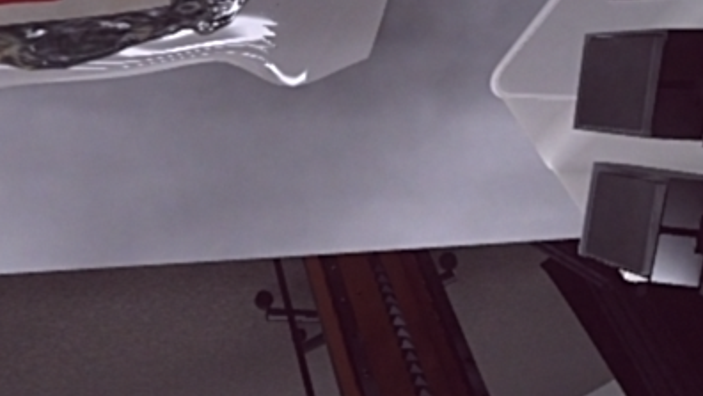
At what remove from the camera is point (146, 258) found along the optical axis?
1.086 feet

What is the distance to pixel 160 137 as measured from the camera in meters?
0.258

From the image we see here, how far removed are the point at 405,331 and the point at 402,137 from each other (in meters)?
0.400

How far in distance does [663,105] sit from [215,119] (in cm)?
16.5

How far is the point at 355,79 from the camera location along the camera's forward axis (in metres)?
0.266

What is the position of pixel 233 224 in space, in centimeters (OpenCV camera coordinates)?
(-6.6, 1.5, 32.9)

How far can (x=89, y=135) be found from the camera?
24.4 cm

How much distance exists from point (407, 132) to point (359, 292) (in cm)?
43.9

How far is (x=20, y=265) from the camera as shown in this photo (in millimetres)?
302

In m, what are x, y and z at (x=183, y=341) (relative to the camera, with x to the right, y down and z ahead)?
(-0.568, 0.483, 1.985)

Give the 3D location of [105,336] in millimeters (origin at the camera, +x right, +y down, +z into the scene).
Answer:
(-765, 430, 1800)

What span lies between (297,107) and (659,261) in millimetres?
151

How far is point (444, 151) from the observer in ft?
1.086

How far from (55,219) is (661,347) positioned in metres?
1.598

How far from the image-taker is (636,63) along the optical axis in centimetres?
17.5

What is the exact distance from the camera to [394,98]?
0.284m

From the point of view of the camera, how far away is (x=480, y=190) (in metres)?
0.375

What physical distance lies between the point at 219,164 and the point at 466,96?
121 millimetres
